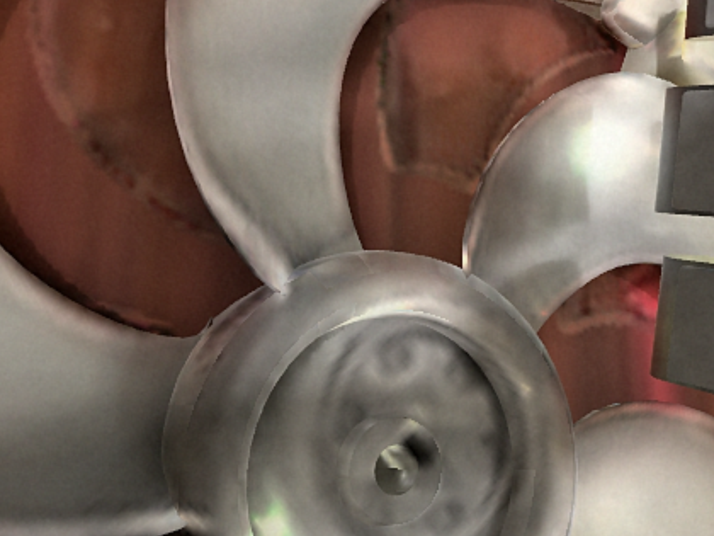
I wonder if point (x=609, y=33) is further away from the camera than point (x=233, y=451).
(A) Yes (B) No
A
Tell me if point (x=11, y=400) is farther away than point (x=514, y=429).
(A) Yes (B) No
B
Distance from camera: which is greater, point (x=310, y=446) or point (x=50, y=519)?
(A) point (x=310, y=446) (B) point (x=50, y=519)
A
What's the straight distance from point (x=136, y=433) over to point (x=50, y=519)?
1 inch
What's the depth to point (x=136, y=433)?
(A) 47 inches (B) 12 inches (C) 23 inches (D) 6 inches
D
